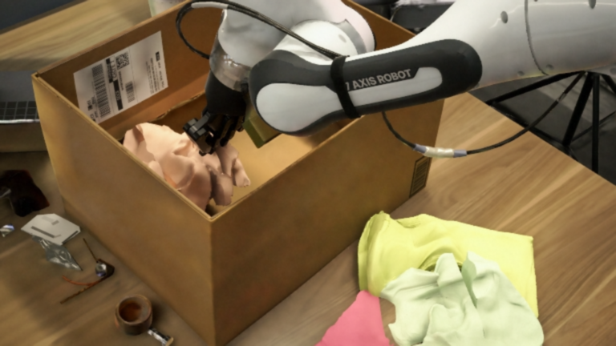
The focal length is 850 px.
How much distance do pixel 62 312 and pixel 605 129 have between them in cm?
190.9

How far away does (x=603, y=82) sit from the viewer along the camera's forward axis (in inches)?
108.37

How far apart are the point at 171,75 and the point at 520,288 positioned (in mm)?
614

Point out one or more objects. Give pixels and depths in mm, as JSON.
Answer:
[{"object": "small card", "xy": [55, 229], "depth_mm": 1278}, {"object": "metal bolt", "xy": [168, 339], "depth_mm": 1138}, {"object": "crumpled plastic packaging", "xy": [61, 255], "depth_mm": 1232}]

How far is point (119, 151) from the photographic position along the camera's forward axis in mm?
1039

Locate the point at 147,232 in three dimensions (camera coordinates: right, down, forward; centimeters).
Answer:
(-20.6, 7.7, 109.5)

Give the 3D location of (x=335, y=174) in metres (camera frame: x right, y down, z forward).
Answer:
(0.037, 0.002, 1.141)

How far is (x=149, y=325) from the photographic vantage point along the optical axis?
3.815ft

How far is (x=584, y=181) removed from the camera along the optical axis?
1.422m

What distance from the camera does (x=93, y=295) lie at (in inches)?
47.23

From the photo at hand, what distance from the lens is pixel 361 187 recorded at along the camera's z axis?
4.026ft

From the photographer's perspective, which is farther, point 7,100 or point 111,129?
point 7,100

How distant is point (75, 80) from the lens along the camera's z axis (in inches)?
46.29

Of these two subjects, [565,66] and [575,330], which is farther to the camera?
[575,330]

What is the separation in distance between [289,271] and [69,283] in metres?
0.318

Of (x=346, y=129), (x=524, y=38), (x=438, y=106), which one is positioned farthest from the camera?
(x=438, y=106)

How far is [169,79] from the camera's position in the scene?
1311mm

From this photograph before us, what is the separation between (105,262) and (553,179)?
738mm
